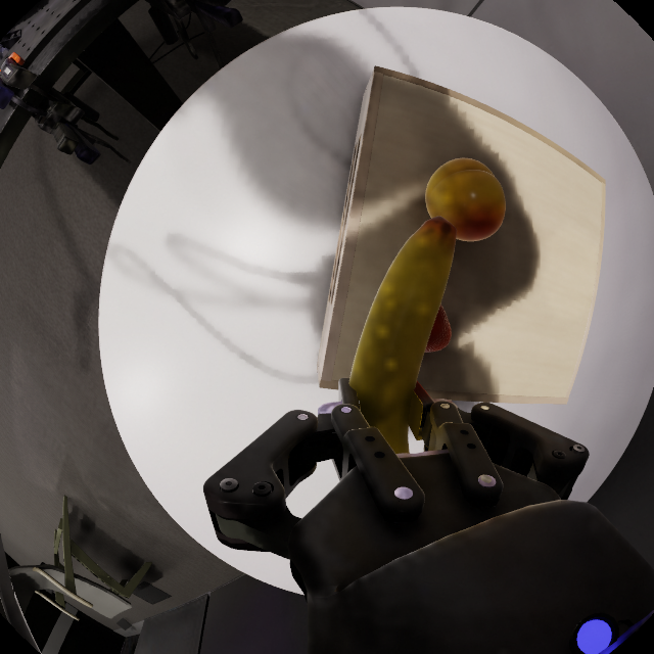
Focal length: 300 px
- Tell me the distance from the viewpoint to the round fruit located at (453, 188). Measure in inches. No need to be exact. Reply in plain English.
- Close to 6 in.
- How much distance separates the camera from the spot at pixel (151, 184) in inches? No need to be exact. Reply in plain English.
- The depth is 9 in.
- How far apart, point to point, are the yellow banana located at (384, 401) and the round fruit located at (453, 188) in inches? No need to be exact. Reply in plain English.
- Straight line: 5 in.
- Camera-to-yellow banana located at (384, 401) range in inches? No need to be exact. Reply in plain English.
- Around 6 in.
- What's the camera depth reading for the spot at pixel (407, 113) in inches? No need to be exact. Reply in plain English.
- I'd say 8 in.
- Measure the spot at pixel (407, 113) to the spot at pixel (446, 337), straight line. Measure in inches. No need to be exact. Reply in plain English.
- Somewhere around 7 in.
- The spot at pixel (151, 208) is how far from the spot at pixel (367, 15) in inches? No need to be exact. Reply in plain English.
- That's roughly 13 in.
- Relative to the camera, is the spot at pixel (446, 337) nearer than the spot at pixel (151, 208)?
- yes
